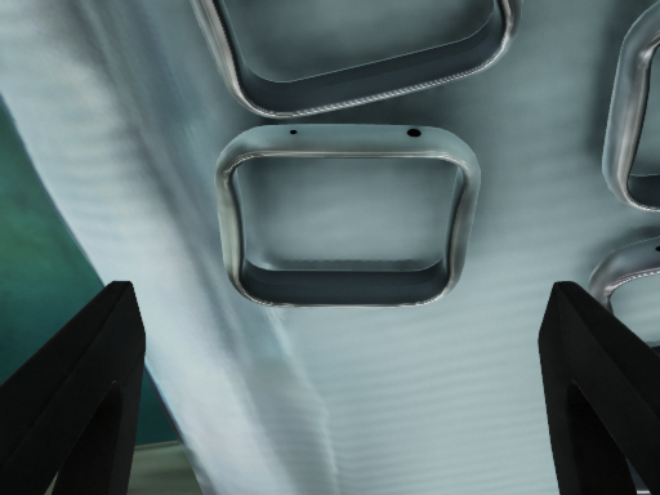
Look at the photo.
Q: Give me the range from the camera to the point at [13, 310]. Report lengths in cm. Digits only.
A: 21.0
Q: Give me the range from the camera to the point at [119, 139]. Report lengths in cm. Digits only.
A: 13.6
Q: Give me the range from the camera to the point at [293, 413]. Report lengths in cm. Digits only.
A: 19.1
Q: Give me the range from the camera to the point at [126, 369]. Report lengths in cm. Digits only.
A: 10.7
